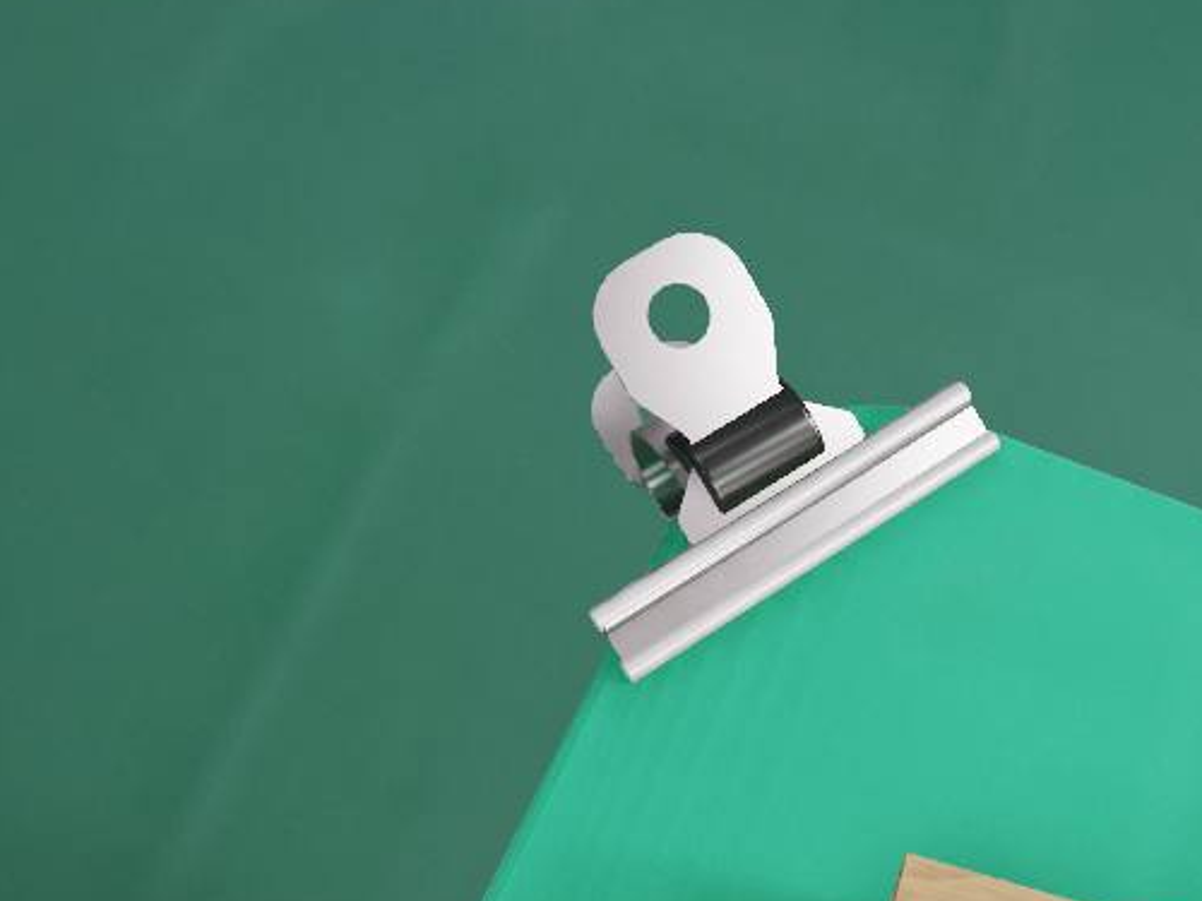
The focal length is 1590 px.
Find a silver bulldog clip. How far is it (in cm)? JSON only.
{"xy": [724, 421], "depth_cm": 26.8}
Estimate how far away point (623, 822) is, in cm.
25.8
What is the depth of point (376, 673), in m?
1.008
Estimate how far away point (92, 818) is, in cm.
97.6
